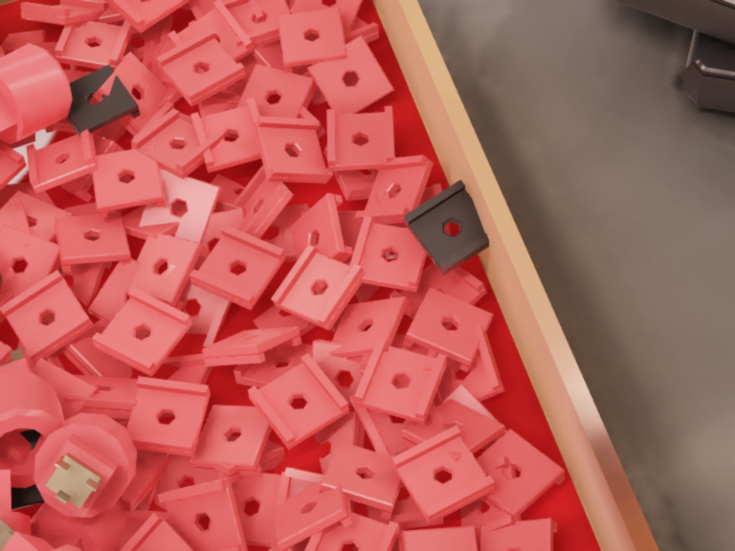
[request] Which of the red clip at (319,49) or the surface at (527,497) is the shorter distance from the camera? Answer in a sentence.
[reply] The surface at (527,497) is closest.
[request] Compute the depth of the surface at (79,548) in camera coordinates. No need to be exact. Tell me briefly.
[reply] Around 32cm.
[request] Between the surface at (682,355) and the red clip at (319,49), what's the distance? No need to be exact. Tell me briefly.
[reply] Approximately 10cm.
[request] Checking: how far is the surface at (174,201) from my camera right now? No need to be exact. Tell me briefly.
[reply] Roughly 38cm from the viewpoint.
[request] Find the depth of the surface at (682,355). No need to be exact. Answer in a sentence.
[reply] I'd say 37cm.
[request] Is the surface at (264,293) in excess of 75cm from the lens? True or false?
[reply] False.
